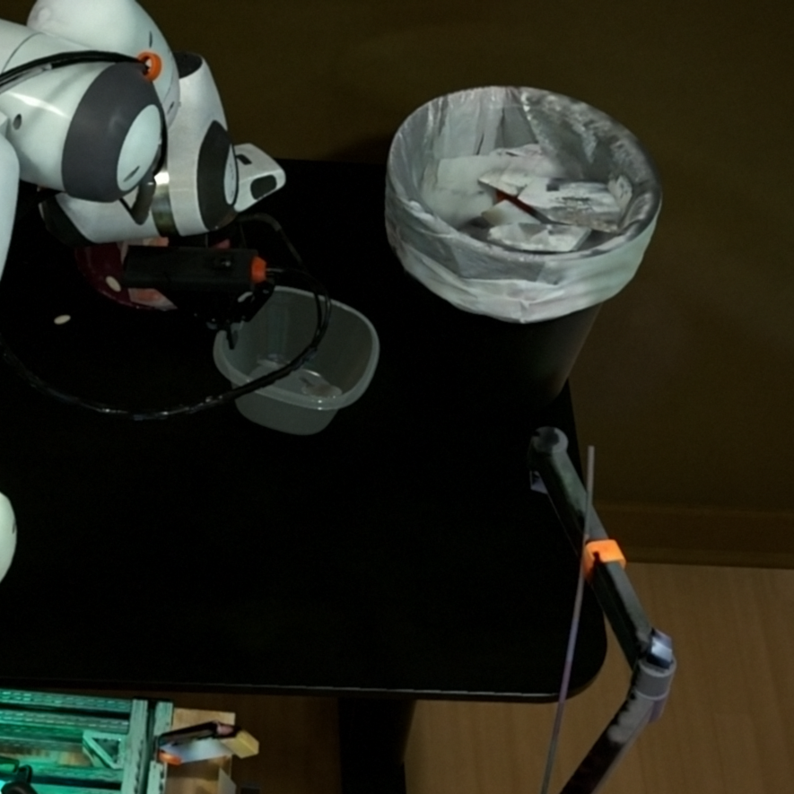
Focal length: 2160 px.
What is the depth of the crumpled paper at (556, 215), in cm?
229.1
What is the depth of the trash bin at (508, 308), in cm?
233.0
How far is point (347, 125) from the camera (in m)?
2.611
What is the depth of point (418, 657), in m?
2.145
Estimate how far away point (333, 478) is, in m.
2.296
